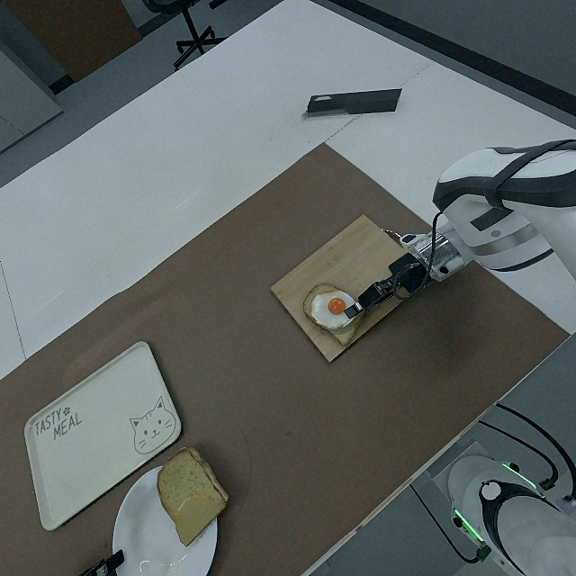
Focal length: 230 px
### Guess how far the black rectangular bar at (391,99) is from the lens. Roughly is fine. Reply in plain English.
The z-distance from the camera to the black rectangular bar at (391,99) is 29 inches.

### How much depth separates the white fried egg at (331,305) from the spot at pixel (261,319)? Roughly is fine. Reply in plain English.
Depth-wise, the spot at pixel (261,319) exceeds the white fried egg at (331,305) by 3 inches.

### what depth is the bread slice at (195,508) at
Roughly is fine. Reply in plain English.
Measured from the camera, the bread slice at (195,508) is 18 inches away.

### How far is the spot at pixel (470,389) from me, looking through this camera? Roughly is fine. Reply in plain English.
In this image, the depth of the spot at pixel (470,389) is roughly 19 inches.

### Judging by depth only, is the spot at pixel (463,500) nearer to the viewer than the white rectangular tray at (131,418)? True or false?
true

### How far is the spot at pixel (111,500) from where the picture was taken? Roughly is fine. Reply in plain English.
In this image, the depth of the spot at pixel (111,500) is roughly 21 inches.

### Verify: the spot at pixel (289,220) has smaller depth from the camera than the spot at pixel (513,177). True or false?
false

### Let me know the depth of the light wooden cutting board at (361,244). Roughly is fine. Reply in plain English.
The camera sees the light wooden cutting board at (361,244) at a depth of 24 inches.

